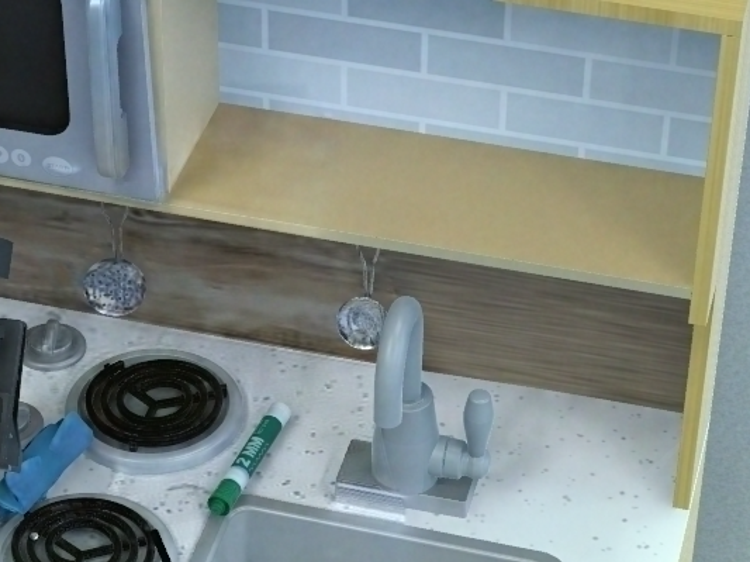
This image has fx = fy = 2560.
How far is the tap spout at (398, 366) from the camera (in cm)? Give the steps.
Real size ≈ 8.7 cm
Edges: (396, 426), (401, 297)
Size in the image = √((401 − 396)² + (426 − 297)²) = 129 px
Distance from the camera = focal length × real size ÷ size in the image = 2560 × 8.7 ÷ 129 = 172.7 cm
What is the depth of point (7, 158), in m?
1.734
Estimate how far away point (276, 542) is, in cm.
185.1
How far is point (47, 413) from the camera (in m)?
1.916
